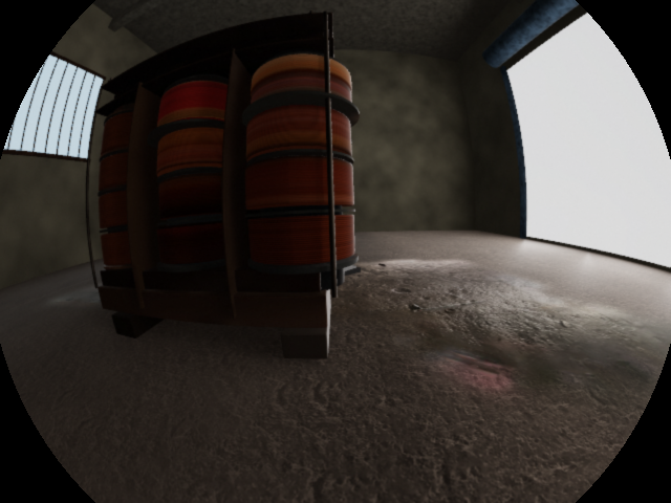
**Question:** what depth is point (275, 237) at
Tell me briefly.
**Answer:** From the viewpoint of this photo, point (275, 237) is 0.411m away.

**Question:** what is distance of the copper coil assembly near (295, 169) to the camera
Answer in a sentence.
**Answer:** The z-distance from the camera to the copper coil assembly near (295, 169) is 0.382m.

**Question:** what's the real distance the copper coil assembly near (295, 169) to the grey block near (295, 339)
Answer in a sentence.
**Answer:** Measured in 3D, the distance from the copper coil assembly near (295, 169) to the grey block near (295, 339) is 0.300m.

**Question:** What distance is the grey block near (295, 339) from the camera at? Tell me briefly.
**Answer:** The grey block near (295, 339) is at a depth of 0.413m.

